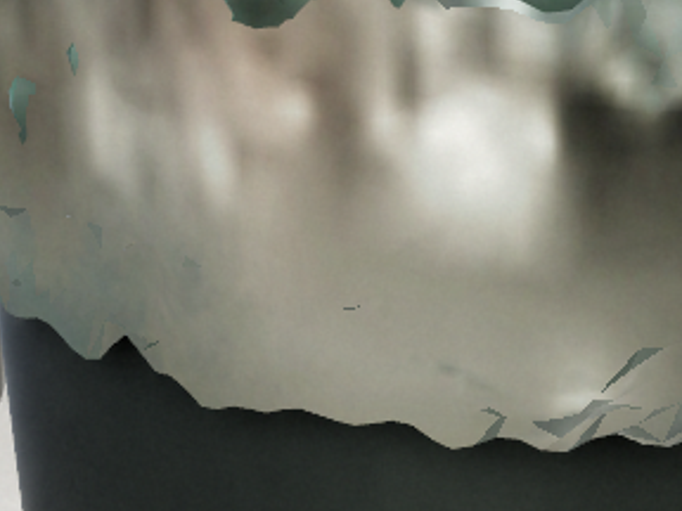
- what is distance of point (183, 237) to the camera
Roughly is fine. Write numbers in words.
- Sixty-eight centimetres.
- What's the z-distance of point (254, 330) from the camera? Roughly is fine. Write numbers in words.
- Sixty-seven centimetres.
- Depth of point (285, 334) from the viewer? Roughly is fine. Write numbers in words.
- Sixty-seven centimetres.
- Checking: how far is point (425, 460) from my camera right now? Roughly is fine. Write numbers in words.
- Sixty-eight centimetres.
